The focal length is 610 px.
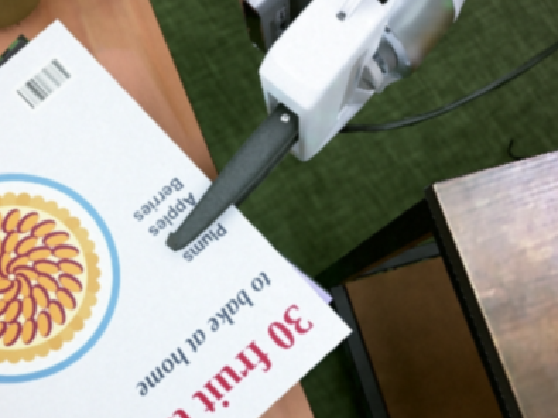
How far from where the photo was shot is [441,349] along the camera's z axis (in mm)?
812

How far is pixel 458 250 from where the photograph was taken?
1.351 feet

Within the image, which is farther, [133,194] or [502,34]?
[502,34]

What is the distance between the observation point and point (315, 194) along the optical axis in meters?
0.999

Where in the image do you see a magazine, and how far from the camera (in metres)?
[48, 325], 0.392 metres

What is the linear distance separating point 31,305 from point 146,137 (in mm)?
129

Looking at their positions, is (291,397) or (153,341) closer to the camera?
(153,341)

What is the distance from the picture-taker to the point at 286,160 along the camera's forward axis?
39.62 inches

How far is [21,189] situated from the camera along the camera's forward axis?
1.307 feet

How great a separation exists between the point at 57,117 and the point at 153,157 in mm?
68

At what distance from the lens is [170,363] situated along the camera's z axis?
15.25 inches

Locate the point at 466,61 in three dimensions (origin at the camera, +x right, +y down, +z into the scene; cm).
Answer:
(34.4, -27.0, 109.9)

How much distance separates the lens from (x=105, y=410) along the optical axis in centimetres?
38.7

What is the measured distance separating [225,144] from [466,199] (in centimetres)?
62.5

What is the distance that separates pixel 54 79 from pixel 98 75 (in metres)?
0.029

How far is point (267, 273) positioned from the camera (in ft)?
1.277

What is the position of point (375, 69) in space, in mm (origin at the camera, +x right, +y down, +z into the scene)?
(61, -89, 386)

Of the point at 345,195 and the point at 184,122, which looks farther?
the point at 345,195
